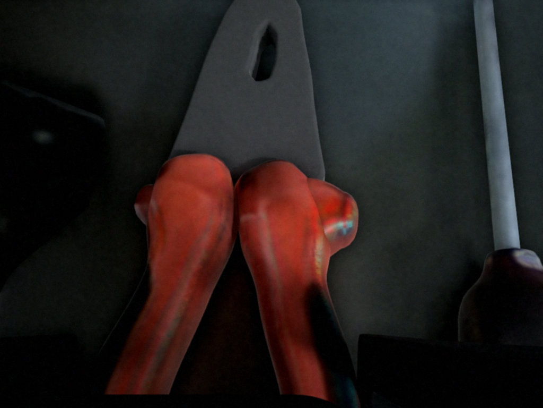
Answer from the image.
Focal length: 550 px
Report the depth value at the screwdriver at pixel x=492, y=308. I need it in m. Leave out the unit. 0.115
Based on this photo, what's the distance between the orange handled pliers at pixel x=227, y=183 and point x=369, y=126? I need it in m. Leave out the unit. 0.053
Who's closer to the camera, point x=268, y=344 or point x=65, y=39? point x=268, y=344
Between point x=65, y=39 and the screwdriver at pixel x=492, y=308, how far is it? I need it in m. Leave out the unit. 0.139
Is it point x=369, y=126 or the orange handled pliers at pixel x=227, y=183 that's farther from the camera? point x=369, y=126
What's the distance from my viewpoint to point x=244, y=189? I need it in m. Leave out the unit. 0.121
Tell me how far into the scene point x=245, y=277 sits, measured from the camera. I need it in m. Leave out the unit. 0.137
